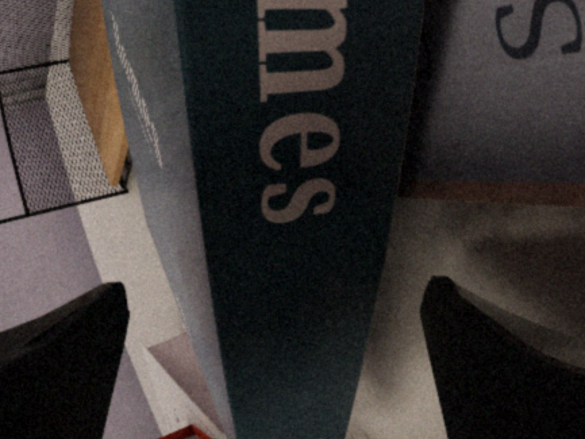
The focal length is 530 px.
What distance is the dark teal book seen at x=273, y=119 from the camera at (m)?
Answer: 0.08 m
Depth to pixel x=557, y=280, please. Measure in m.
Answer: 0.14 m
I'd like to know which is nearer the camera: pixel x=504, y=222 or pixel x=268, y=299.
Answer: Pixel x=268, y=299
From the camera, how far is pixel x=545, y=339 (m)?
Answer: 0.09 m
Would you say pixel x=210, y=124 or pixel x=43, y=311 is farther from the camera?
Answer: Pixel x=43, y=311
What's the camera's distance to pixel x=347, y=328 (m)?
Answer: 0.13 m
What is the true 3D distance from pixel x=347, y=328 to the dark teal book seen at x=273, y=119 (m)?
Answer: 0.07 m
